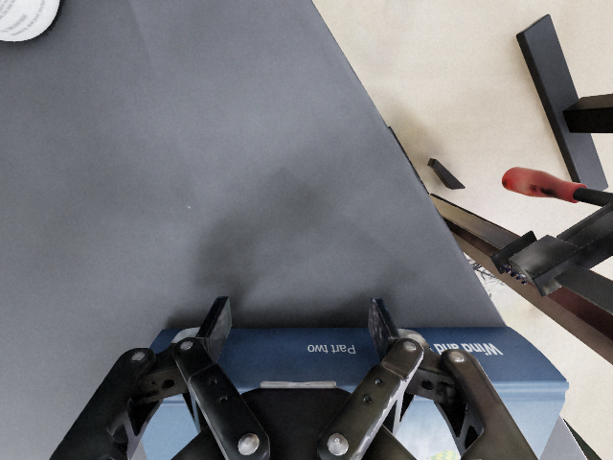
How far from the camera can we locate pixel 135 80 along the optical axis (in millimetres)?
135

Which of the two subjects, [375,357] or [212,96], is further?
[375,357]

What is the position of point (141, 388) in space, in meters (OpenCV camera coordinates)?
(-0.069, 0.066, 0.115)

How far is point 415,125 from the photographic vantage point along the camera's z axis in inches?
32.83

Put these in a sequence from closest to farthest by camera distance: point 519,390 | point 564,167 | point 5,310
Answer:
point 519,390 < point 5,310 < point 564,167

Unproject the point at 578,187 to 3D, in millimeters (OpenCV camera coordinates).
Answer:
(231, -36, 233)

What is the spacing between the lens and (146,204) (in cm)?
15.6

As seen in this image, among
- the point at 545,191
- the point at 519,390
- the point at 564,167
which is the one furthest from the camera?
the point at 564,167

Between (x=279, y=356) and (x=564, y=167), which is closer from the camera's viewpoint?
(x=279, y=356)

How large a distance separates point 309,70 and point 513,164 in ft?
3.297

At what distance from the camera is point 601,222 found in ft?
0.657

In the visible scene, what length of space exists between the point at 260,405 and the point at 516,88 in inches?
41.83

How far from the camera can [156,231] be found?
0.161m

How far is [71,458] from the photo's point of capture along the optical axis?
0.260ft

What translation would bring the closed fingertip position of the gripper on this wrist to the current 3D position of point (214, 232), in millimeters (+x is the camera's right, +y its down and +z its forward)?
(-51, -44, -18)

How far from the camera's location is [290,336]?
175 millimetres

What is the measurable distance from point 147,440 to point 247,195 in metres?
0.150

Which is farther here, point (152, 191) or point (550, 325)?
point (550, 325)

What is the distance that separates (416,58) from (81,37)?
863 millimetres

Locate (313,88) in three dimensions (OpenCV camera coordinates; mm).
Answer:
(4, -71, 137)

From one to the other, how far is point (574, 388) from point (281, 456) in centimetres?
176.1

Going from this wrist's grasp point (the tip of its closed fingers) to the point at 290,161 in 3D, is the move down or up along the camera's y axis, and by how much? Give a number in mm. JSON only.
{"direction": "up", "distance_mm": 82}

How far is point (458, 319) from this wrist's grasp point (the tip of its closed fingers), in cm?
10.8

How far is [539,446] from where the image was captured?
162 millimetres

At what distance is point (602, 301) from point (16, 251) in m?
0.353

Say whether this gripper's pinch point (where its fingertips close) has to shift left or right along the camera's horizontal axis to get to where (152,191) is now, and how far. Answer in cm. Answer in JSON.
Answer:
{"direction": "left", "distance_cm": 8.2}

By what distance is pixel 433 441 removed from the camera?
6.28 inches
